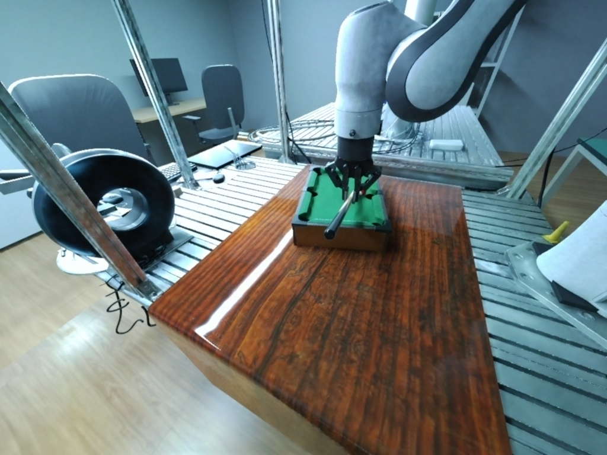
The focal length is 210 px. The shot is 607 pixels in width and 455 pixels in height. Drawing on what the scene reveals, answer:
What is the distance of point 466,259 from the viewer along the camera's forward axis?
50.2 cm

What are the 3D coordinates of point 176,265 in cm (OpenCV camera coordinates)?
(-31.6, 9.6, 53.5)

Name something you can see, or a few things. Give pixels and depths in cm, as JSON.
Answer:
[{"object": "laptop", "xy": [222, 155], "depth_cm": 110.0}, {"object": "white rectangular block", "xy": [445, 146], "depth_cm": 85.3}]

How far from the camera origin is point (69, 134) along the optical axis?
3.510ft

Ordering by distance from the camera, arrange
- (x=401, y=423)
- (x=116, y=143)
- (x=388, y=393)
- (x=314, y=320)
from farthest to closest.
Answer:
1. (x=116, y=143)
2. (x=314, y=320)
3. (x=388, y=393)
4. (x=401, y=423)

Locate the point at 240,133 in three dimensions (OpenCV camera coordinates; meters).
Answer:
(-0.339, -0.504, 1.150)

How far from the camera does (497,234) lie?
579 millimetres

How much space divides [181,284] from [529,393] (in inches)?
24.85

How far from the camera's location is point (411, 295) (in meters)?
0.435

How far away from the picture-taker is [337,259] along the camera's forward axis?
0.522 metres

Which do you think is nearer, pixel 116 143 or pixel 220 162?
pixel 220 162

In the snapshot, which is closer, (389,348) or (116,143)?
(389,348)

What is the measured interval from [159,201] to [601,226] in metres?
0.880

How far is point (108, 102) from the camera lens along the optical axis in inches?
45.60

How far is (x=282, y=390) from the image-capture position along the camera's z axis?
32.1 centimetres

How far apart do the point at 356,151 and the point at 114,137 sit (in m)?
1.495

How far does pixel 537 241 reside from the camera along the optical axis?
0.517m

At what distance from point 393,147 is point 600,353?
2.636ft
